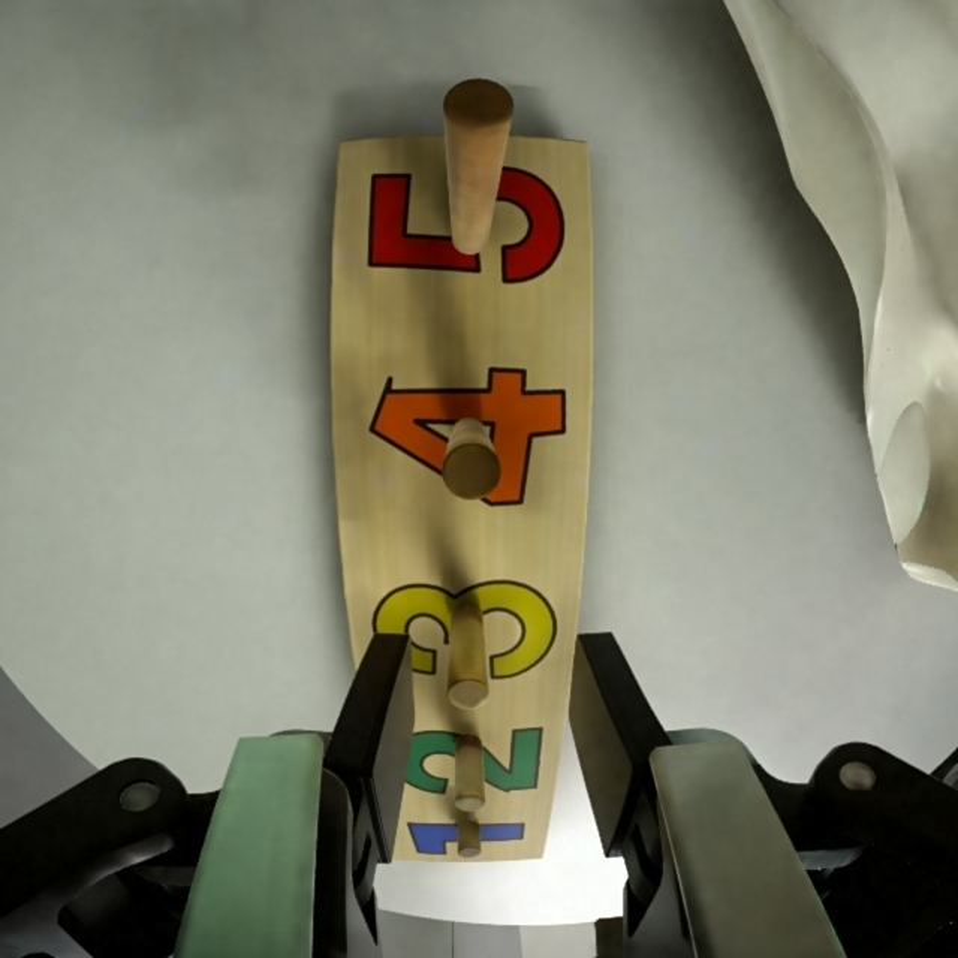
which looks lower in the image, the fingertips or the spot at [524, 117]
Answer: the fingertips
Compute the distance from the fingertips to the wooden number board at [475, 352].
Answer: approximately 6.4 centimetres
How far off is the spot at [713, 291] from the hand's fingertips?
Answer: approximately 10.4 centimetres
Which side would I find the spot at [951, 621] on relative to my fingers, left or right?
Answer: right
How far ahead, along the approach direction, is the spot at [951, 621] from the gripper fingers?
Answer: approximately 4.0 centimetres
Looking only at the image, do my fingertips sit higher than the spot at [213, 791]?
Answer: yes
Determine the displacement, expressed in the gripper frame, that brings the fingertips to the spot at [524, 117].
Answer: right 0.8 centimetres; up 12.4 centimetres; forward 2.9 centimetres
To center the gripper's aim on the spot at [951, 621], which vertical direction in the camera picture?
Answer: down
